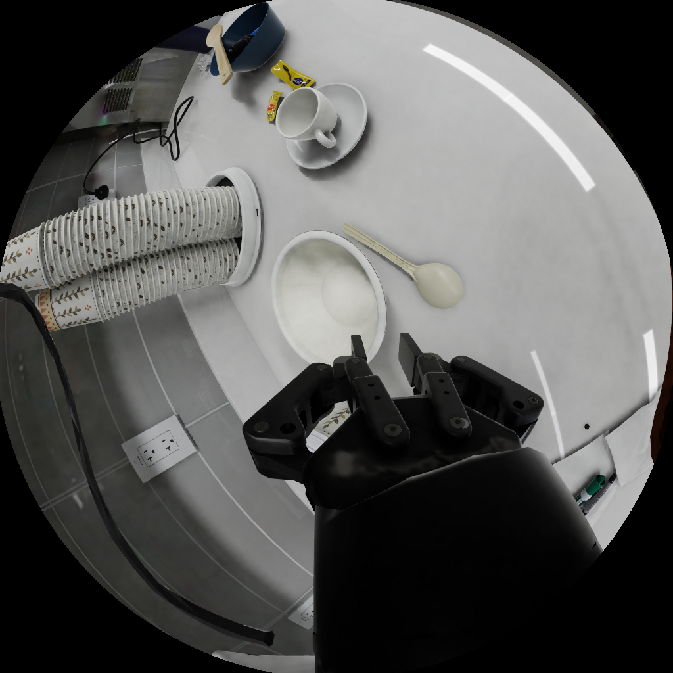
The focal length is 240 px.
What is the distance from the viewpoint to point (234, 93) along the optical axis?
0.254 m

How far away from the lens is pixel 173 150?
0.473 m

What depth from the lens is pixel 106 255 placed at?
0.582 feet

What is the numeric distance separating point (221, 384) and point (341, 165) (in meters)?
0.388

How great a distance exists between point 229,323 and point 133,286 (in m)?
0.211

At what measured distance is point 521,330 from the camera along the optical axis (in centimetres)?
17.0

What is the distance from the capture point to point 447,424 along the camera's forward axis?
70mm

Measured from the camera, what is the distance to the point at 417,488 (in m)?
0.035

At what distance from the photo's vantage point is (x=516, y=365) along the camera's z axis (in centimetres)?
18.2

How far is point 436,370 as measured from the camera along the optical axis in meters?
0.111

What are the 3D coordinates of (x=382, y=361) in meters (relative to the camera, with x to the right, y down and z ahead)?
(0.055, 0.031, 0.281)

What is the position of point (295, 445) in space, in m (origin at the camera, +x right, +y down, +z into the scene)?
(-0.014, 0.038, 0.075)

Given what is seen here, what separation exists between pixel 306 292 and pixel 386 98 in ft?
0.849

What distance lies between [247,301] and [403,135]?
14.54 inches

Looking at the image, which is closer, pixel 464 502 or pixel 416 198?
pixel 464 502

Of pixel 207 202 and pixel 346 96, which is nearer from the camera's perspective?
pixel 346 96

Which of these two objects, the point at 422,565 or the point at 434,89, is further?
the point at 434,89

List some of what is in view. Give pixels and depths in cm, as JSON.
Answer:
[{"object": "small white cup", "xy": [298, 121], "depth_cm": 19.1}, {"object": "white round tray", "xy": [251, 215], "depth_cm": 30.6}, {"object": "white bowl", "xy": [318, 265], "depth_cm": 28.2}, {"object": "cream plastic spoon", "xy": [431, 282], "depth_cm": 20.2}]
